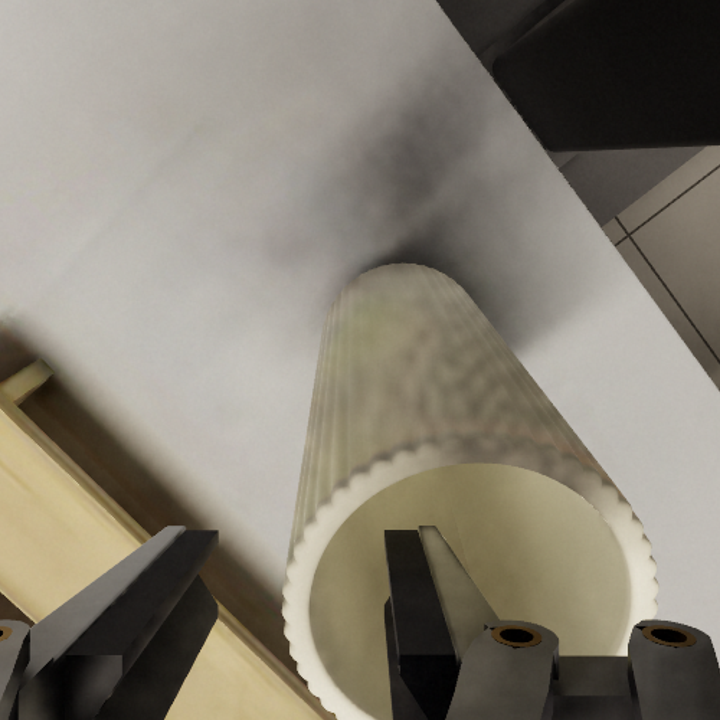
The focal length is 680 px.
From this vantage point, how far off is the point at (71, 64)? 30 centimeters
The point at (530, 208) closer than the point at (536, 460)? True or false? false
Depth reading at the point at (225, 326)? 33 centimeters
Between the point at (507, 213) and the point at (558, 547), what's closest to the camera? the point at (558, 547)
